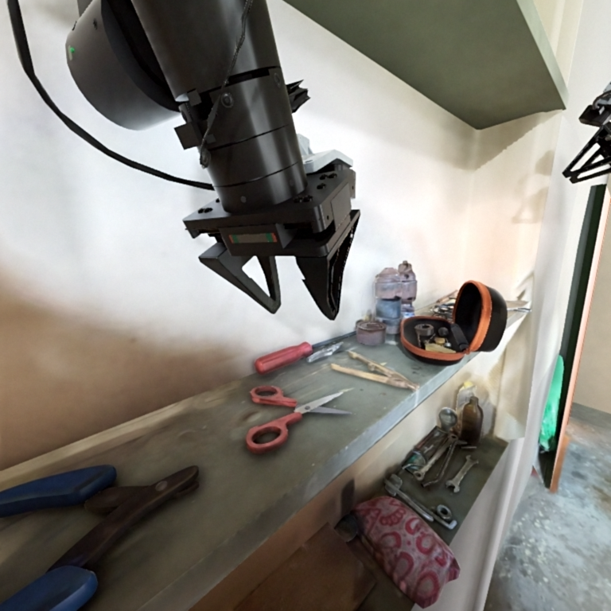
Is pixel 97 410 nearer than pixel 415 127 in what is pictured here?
Yes

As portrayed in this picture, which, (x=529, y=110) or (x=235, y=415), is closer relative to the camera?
(x=235, y=415)

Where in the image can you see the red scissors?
[313,406]

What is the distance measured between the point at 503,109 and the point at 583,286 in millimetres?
1274

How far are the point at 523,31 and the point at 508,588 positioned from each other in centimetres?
194.7

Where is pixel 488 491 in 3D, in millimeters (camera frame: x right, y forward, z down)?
(523, 737, 529)

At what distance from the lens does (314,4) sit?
321 mm

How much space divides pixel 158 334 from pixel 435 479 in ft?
2.51

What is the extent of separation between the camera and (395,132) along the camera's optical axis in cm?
49.7

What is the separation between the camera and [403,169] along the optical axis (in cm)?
53.6

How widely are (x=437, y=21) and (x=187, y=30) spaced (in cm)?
43.8

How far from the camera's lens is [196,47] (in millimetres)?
106

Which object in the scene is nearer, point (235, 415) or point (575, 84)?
point (235, 415)

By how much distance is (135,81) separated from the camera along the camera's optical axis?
13.5 cm

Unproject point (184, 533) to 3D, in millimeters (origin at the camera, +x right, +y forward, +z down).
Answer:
(-80, 172, 152)

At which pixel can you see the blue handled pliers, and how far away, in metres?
[59,585], 0.136 metres

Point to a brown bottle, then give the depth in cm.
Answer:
[472,416], 78.2 cm

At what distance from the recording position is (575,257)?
1353 mm

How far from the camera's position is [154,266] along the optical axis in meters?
0.28

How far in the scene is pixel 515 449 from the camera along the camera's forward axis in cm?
83.8
